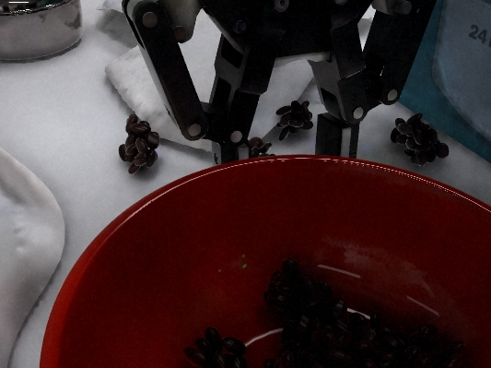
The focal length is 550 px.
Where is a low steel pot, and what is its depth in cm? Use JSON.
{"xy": [66, 19], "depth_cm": 40.9}
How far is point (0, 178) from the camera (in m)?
0.269
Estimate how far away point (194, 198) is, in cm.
20.7
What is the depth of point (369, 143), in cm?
33.4
